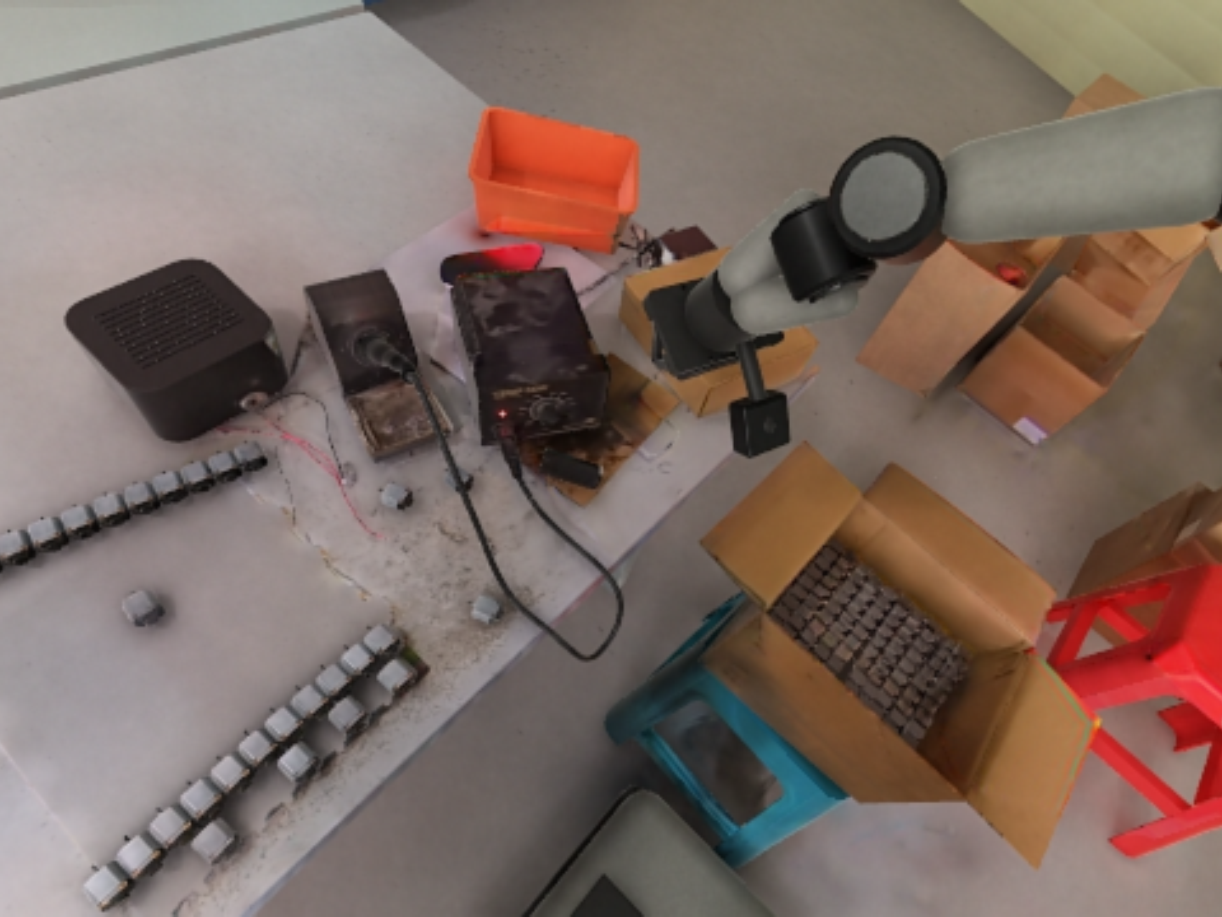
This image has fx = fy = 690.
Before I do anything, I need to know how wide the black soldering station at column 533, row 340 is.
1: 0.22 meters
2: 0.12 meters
2
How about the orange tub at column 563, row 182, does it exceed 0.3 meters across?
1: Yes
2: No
2
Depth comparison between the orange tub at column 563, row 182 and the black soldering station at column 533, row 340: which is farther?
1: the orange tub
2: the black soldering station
1
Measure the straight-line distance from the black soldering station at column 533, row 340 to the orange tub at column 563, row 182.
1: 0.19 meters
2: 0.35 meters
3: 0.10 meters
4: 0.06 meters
2
